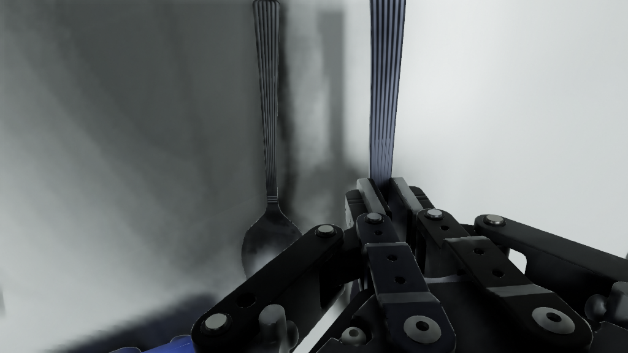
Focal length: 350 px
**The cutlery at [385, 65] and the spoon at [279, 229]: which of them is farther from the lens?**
the spoon

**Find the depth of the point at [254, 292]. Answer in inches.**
3.6 inches

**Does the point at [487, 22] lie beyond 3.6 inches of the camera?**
yes

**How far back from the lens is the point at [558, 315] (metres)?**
0.067 metres

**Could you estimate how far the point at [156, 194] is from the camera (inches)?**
8.3 inches

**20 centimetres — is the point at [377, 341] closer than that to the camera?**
yes

